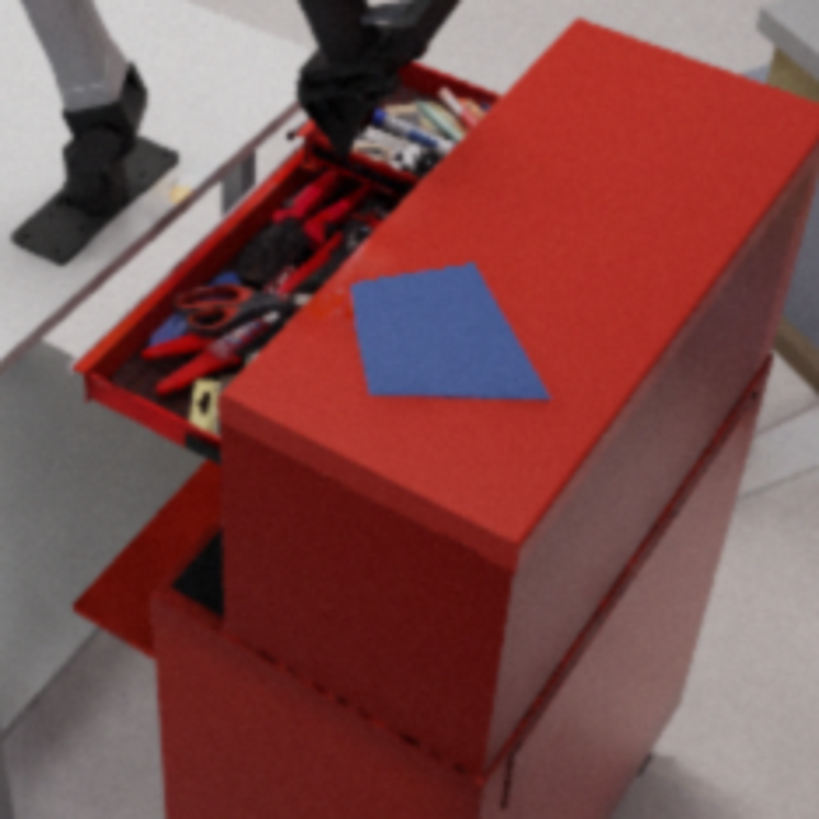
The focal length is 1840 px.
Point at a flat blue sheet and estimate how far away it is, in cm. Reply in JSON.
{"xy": [411, 355], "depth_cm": 146.2}
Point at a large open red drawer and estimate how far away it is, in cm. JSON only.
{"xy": [117, 358], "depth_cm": 167.9}
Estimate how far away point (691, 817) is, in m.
2.32
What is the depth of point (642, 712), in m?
2.08
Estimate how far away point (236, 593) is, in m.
1.61
